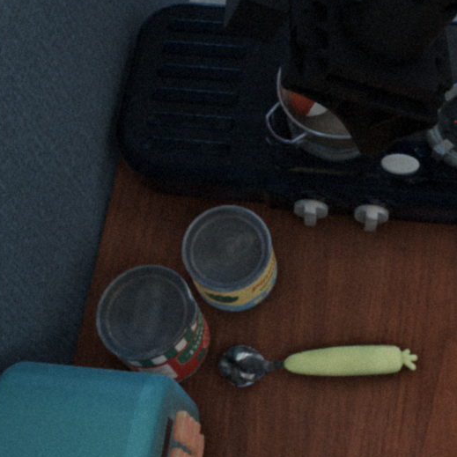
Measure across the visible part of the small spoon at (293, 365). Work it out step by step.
True size ~ 14.6 cm
Edge pixels: (218, 365), (415, 365)
Size in pixels = 415 - 218 = 197 px
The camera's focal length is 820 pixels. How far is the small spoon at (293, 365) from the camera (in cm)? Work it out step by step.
Distance from the camera = focal length * true size / size in pixels = 820 * 14.6 / 197 = 60.8 cm
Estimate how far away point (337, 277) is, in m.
0.647
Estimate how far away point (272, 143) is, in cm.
65.2
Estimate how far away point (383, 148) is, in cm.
55.0
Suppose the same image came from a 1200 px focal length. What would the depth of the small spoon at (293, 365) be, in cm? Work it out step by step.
Distance from the camera = focal length * true size / size in pixels = 1200 * 14.6 / 197 = 88.9 cm
